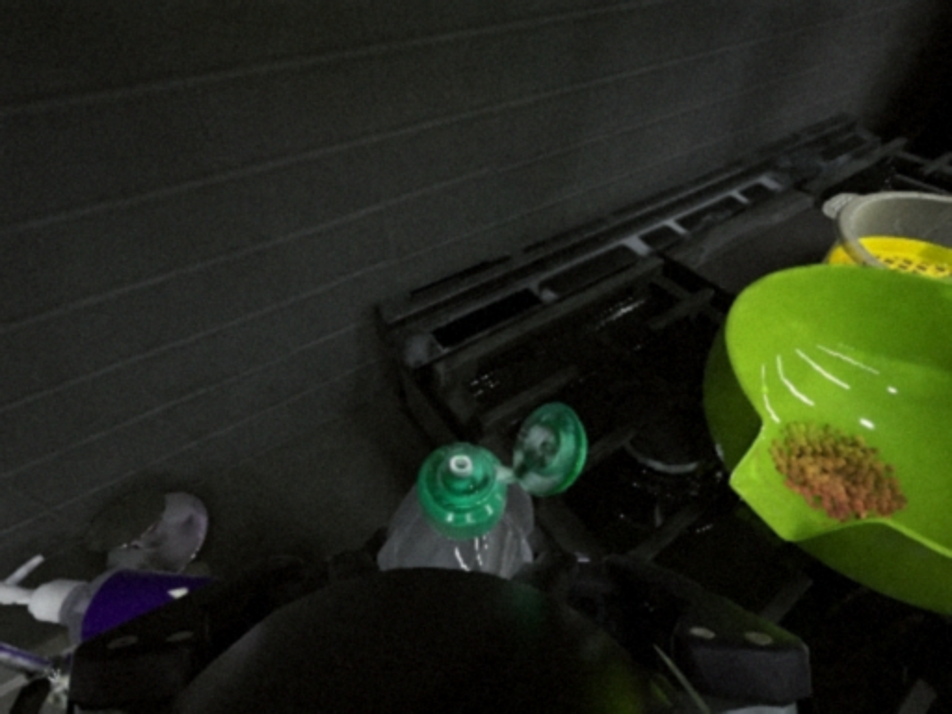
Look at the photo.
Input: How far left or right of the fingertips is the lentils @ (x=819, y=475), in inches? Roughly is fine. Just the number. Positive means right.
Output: +8
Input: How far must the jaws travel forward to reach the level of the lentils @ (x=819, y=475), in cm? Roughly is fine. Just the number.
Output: 8
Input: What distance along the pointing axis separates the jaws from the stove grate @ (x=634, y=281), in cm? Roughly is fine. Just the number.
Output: 21
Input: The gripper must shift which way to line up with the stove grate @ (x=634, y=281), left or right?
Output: right
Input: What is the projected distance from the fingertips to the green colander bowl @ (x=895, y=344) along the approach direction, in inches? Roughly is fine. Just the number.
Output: 3
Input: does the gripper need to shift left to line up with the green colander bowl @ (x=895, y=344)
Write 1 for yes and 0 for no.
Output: 0
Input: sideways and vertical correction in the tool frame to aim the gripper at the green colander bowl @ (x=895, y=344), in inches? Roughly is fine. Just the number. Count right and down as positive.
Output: +11, -4
